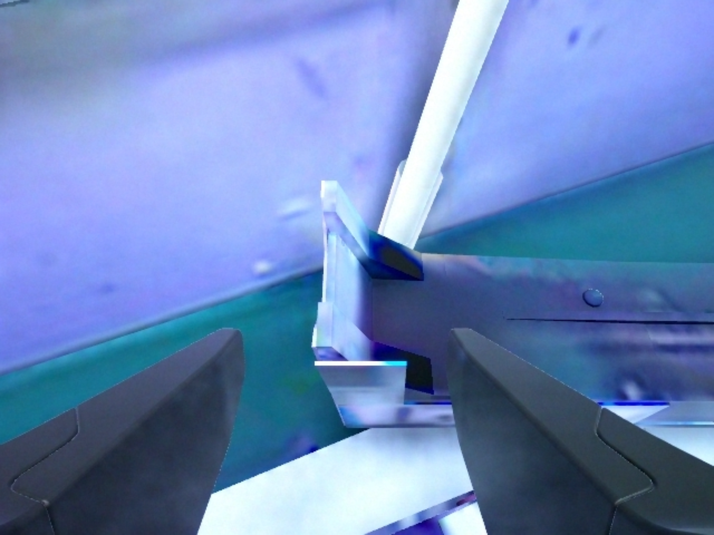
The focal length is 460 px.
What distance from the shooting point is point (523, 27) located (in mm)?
132

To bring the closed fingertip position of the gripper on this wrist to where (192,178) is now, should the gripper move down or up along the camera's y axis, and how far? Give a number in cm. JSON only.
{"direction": "up", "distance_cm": 4.2}

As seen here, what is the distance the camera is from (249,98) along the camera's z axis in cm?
11.8

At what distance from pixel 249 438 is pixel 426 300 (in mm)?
72

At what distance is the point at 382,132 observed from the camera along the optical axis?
0.461ft

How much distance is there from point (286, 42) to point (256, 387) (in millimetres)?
105

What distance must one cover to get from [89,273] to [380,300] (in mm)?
88

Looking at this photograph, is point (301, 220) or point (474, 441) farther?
point (301, 220)

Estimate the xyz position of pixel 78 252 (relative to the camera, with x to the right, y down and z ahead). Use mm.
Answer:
(-80, -4, 133)

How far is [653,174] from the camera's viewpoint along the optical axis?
0.665 feet

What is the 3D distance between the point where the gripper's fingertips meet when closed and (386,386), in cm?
1.6

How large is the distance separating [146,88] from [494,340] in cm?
10.8

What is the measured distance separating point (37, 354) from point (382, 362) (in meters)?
0.132

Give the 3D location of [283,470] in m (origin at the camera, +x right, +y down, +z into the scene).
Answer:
(-0.022, 0.061, 0.138)

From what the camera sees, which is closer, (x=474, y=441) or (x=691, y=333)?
(x=474, y=441)

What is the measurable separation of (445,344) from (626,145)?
0.423 feet

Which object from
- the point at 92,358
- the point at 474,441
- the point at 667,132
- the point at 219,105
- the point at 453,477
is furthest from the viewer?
the point at 667,132

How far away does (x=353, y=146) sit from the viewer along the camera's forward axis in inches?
5.54

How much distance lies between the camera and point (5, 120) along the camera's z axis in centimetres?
10.2

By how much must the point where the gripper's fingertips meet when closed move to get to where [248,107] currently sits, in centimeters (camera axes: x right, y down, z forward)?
(-2.6, -5.9, 2.6)

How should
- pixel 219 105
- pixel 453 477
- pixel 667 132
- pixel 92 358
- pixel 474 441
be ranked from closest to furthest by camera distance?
pixel 474 441 → pixel 219 105 → pixel 453 477 → pixel 92 358 → pixel 667 132

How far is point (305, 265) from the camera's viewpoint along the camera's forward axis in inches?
6.79

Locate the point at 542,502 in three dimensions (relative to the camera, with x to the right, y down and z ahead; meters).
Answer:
(0.022, 0.027, 0.054)

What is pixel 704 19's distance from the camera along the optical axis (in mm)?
154

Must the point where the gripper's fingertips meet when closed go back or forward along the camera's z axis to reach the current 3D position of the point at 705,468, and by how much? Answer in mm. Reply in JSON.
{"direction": "back", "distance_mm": 48}

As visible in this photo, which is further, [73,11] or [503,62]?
[503,62]

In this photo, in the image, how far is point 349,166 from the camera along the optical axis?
146 mm
